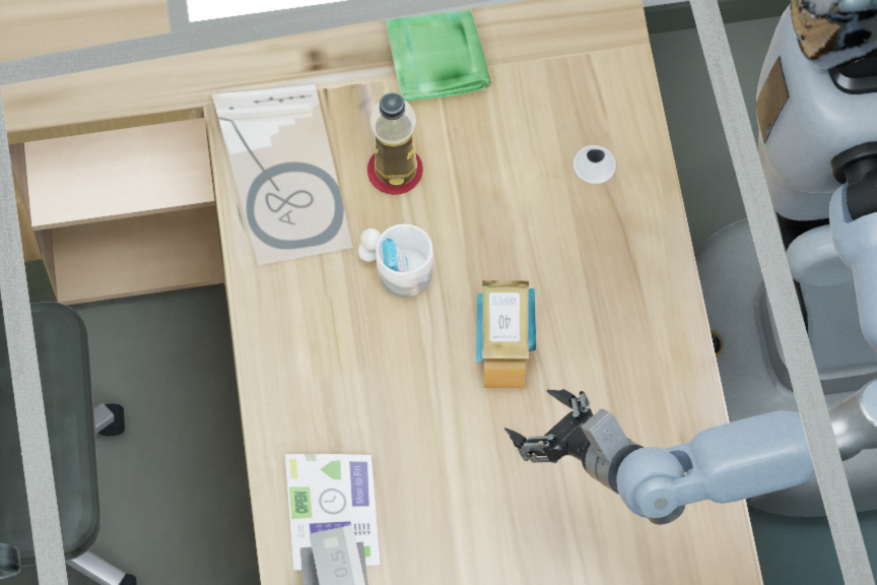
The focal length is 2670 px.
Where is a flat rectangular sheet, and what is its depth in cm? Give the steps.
Position in the image: (259, 149)
Endpoints: (235, 181), (331, 159)
Span in pixels = sqrt((331 - 235)^2 + (181 - 159)^2) = 98 px
Real span ≈ 16.4 cm
Depth = focal length * real span / span in pixels = 2670 * 16.4 / 98 = 446.8 cm
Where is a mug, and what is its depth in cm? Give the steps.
Position in the image: (410, 244)
Endpoints: (395, 225), (395, 296)
Span in pixels = 296 - 225 = 71 px
Real span ≈ 11.9 cm
Depth = focal length * real span / span in pixels = 2670 * 11.9 / 71 = 447.5 cm
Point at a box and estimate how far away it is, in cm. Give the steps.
Position in the image: (329, 555)
Endpoints: (314, 563), (359, 554)
Span in pixels = sqrt((359 - 314)^2 + (563 - 554)^2) = 46 px
Real span ≈ 6.7 cm
Depth = focal length * real span / span in pixels = 2670 * 6.7 / 46 = 388.9 cm
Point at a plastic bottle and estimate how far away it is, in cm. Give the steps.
Position in the image: (397, 157)
Endpoints: (374, 144), (415, 143)
Span in pixels = sqrt((415 - 374)^2 + (144 - 143)^2) = 41 px
Real span ≈ 6.5 cm
Depth = focal length * real span / span in pixels = 2670 * 6.5 / 41 = 423.3 cm
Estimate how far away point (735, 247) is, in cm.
492.2
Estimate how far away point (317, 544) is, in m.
3.971
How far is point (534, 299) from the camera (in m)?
4.227
